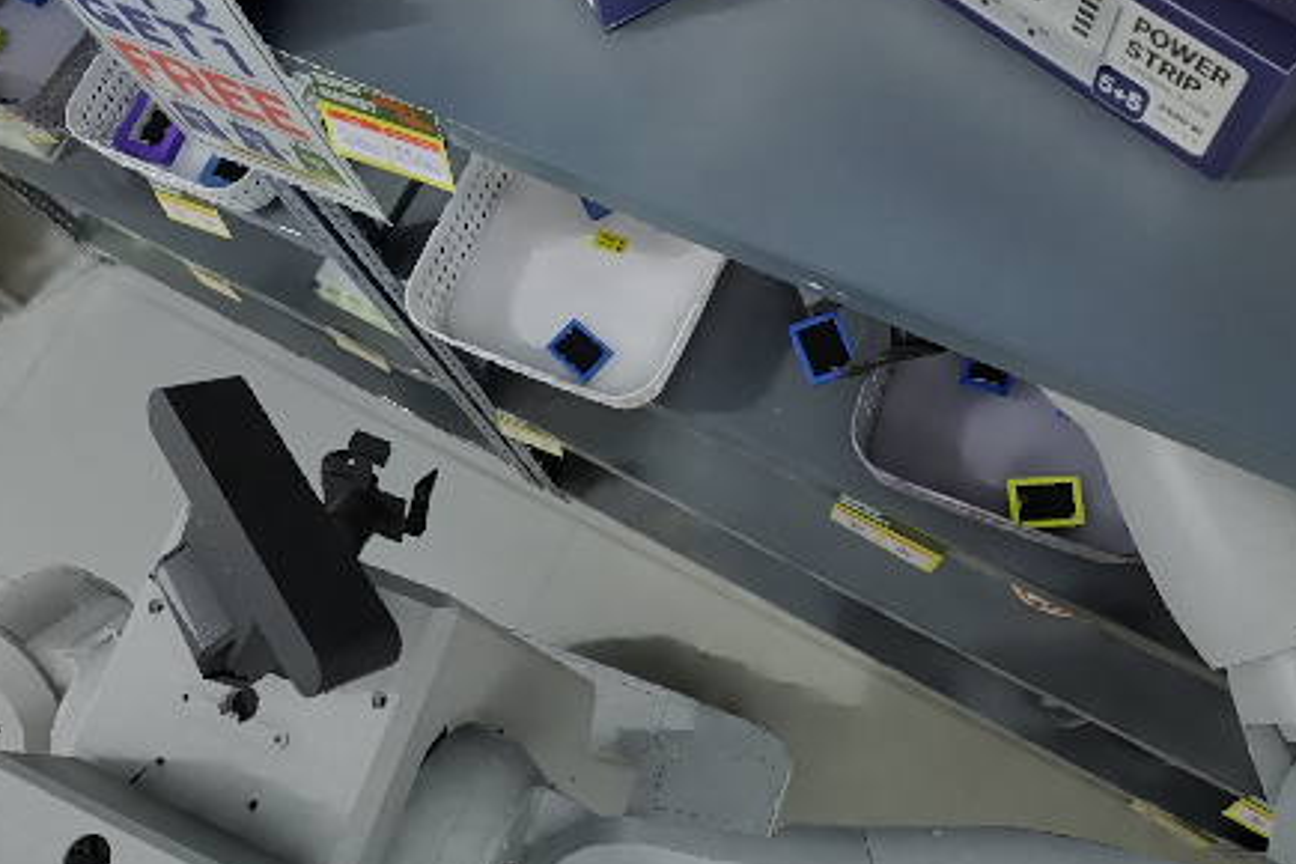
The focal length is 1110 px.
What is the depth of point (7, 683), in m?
0.697
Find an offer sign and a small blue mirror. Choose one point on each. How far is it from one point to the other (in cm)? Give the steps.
Offer sign: pixel (135, 4), depth ≈ 76.3 cm
Small blue mirror: pixel (832, 347), depth ≈ 88.3 cm
Offset across the image ≈ 55.9 cm
Depth offset = 88.3 - 76.3 = 12.0 cm
Total distance = √(offset across the image² + depth offset²) = √(55.9² + 12.0²) = 57.2 cm
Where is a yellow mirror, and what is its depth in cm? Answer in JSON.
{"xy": [1059, 507], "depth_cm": 90.1}
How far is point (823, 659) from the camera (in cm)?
173.2
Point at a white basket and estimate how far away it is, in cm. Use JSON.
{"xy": [499, 290], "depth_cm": 108.3}
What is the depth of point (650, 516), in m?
1.785
